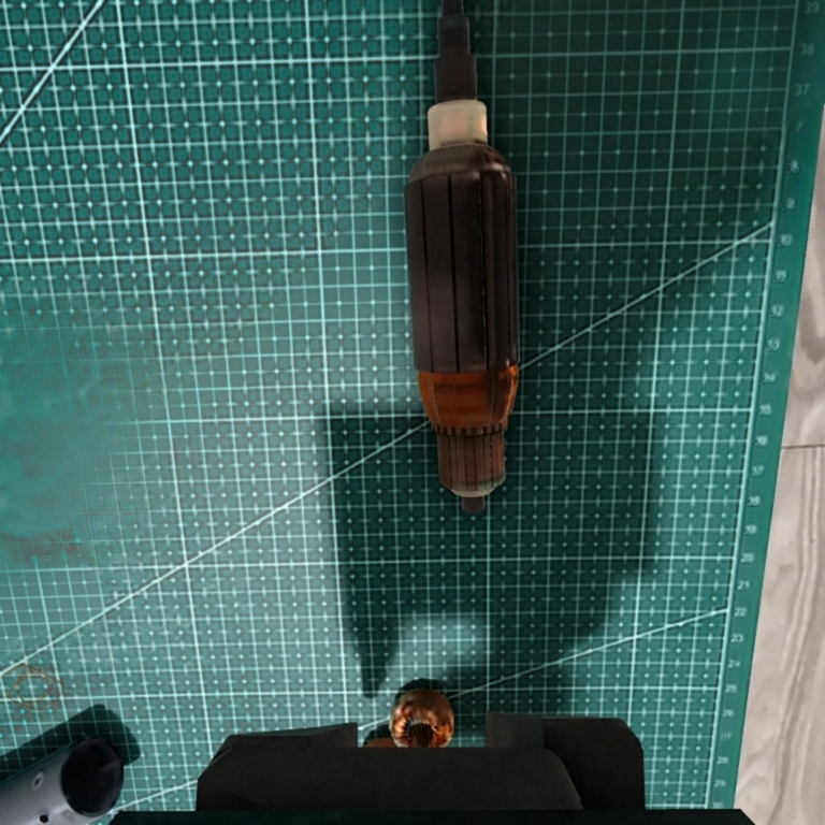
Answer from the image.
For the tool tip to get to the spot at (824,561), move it 33.3 cm to the right, 0.7 cm up and 28.9 cm forward.
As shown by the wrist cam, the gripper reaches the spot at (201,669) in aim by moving up.
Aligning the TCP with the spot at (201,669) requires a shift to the left.
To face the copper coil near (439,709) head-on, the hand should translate 0.6 cm to the right and 0.6 cm up.
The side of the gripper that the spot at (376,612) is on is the left.
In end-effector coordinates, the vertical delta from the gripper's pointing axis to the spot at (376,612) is 3.8 cm up.
